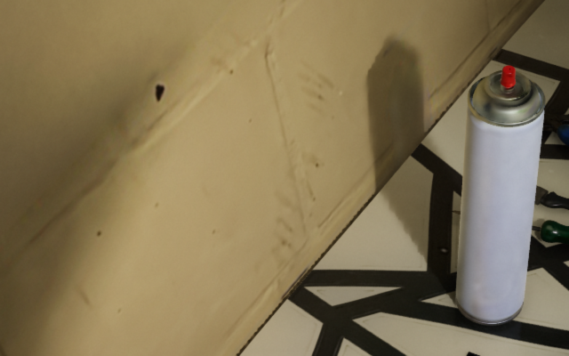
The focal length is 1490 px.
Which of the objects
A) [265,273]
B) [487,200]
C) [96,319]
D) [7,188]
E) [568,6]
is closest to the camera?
[7,188]

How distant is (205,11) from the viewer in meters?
1.026

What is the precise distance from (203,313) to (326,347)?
0.108 meters

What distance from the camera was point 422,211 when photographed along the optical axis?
4.059ft

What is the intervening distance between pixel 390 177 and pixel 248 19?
0.894 feet

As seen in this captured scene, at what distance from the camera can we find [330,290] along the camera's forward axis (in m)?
1.179

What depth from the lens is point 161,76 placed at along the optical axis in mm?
999

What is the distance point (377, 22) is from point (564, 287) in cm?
25.9

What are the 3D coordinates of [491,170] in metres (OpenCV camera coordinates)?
(0.143, -0.005, 1.032)

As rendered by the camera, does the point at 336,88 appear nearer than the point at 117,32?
No

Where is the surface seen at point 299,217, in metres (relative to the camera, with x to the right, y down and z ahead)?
(0.012, 0.031, 1.170)

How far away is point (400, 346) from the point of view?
113.5 centimetres

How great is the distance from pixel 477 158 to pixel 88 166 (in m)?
0.271

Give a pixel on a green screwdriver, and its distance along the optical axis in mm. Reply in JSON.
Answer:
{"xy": [556, 231], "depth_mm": 1192}

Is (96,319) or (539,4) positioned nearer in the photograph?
(96,319)

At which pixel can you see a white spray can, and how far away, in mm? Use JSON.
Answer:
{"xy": [499, 143], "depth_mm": 1012}

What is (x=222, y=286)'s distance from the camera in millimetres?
1102

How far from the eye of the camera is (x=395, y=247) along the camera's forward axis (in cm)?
120.9

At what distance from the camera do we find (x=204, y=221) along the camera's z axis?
1.064m
